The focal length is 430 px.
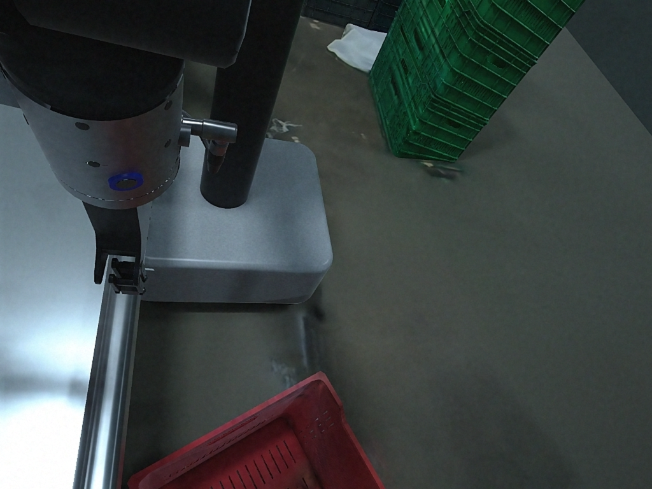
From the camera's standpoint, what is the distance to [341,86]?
208.2cm

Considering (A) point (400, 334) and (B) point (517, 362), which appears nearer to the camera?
(A) point (400, 334)

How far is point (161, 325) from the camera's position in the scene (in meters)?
1.152

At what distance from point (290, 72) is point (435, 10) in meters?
0.701

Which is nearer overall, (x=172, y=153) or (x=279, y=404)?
(x=172, y=153)

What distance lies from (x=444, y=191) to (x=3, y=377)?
176.7 centimetres

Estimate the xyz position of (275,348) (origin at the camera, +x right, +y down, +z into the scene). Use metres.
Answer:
(-0.145, 0.298, 1.221)

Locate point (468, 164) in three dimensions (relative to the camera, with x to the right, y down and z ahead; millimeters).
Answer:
(689, -387, 2061)

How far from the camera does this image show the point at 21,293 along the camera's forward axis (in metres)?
0.368

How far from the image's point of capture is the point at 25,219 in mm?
405

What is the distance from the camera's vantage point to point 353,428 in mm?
1165

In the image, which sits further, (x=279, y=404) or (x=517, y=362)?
(x=517, y=362)

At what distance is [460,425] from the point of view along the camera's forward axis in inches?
50.20

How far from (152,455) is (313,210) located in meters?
0.725

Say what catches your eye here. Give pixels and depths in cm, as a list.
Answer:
- green crate (422,126): 176.5 cm

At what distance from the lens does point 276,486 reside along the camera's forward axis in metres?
1.021

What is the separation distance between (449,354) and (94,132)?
1.414 m

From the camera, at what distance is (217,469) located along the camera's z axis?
3.285 feet
